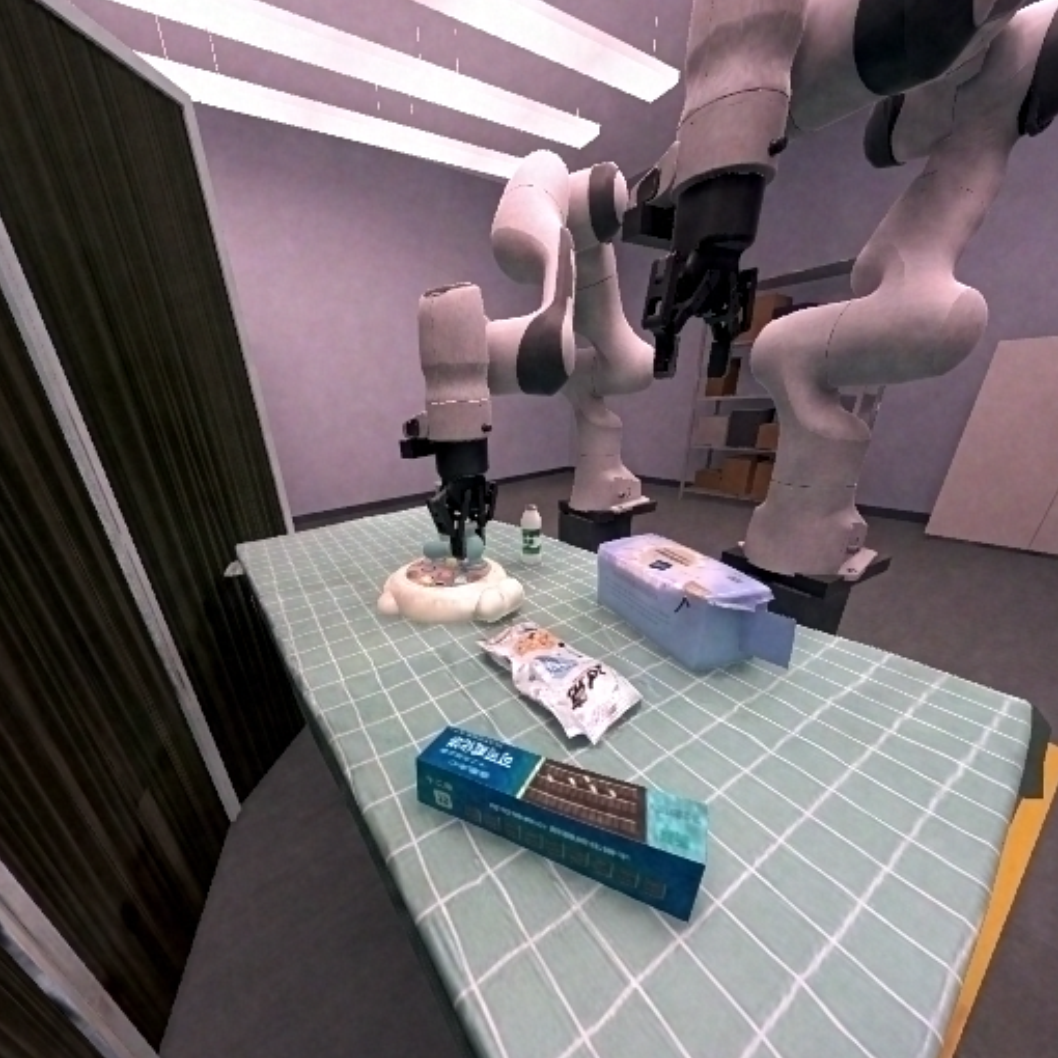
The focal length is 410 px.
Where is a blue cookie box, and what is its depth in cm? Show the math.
Location: (523, 793)
Opposite edges: (429, 742), (705, 867)
Size in pixels = sqrt((705 - 429)**2 + (867 - 742)**2) = 303 px
Actual size ~ 20.1 cm
Depth = focal length * actual size / size in pixels = 410 * 20.1 / 303 = 27.2 cm
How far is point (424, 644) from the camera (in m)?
0.56
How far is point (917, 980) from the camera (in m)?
0.22
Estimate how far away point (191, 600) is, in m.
0.98
